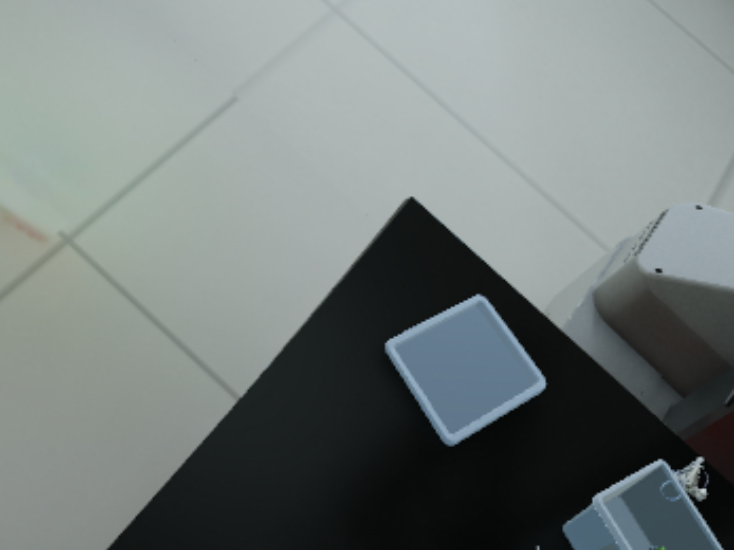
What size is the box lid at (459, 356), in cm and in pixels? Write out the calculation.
Physical span: about 12.8 cm
Edge pixels: (435, 317), (498, 418)
Span in the image = sqrt((498 - 435)^2 + (418 - 317)^2) = 119 px
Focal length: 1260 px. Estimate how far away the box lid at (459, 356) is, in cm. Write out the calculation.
Depth = focal length * physical span / span in the image = 1260 * 12.8 / 119 = 135.5 cm
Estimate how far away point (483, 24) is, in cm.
255.4
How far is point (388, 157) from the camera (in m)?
2.200
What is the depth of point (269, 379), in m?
1.269
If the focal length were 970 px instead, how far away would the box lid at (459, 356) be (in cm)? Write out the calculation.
Depth = focal length * physical span / span in the image = 970 * 12.8 / 119 = 104.3 cm
